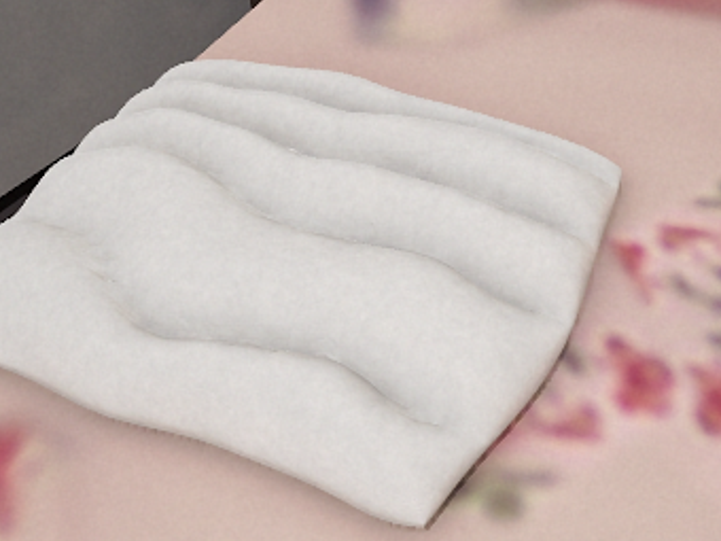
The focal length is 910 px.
Please report the distance between the lens and the surface at (100, 217). Answer in inches.

Approx. 9.8 inches.

Please report the distance between the lens and the white cloth seen at (147, 289). Answer in inches.

Approx. 8.9 inches.

Please report the distance between the lens and the surface at (459, 130). Answer in inches.

Approx. 9.7 inches.

Please report the distance between the lens and the surface at (541, 94). Answer in inches.

Approx. 11.0 inches.

Please report the distance between the lens and the surface at (520, 425). Answer in inches.

Approx. 7.9 inches.

Please report the distance between the lens and the surface at (221, 230). Answer in inches.

Approx. 9.1 inches.

What is the depth value of the surface at (1, 455), in inches?

Approx. 8.5 inches.

